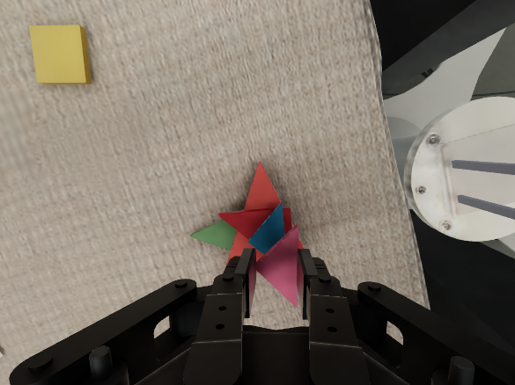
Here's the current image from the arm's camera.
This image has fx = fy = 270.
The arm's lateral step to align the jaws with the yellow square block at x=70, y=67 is 6 in to the left.
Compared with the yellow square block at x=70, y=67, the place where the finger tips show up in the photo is lower.
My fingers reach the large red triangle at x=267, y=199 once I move 0 in to the left, 1 in up and 2 in forward.
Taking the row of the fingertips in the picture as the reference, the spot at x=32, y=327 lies below it.
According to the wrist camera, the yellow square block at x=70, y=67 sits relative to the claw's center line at 5 in up.
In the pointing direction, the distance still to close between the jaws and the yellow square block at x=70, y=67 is 2 in.
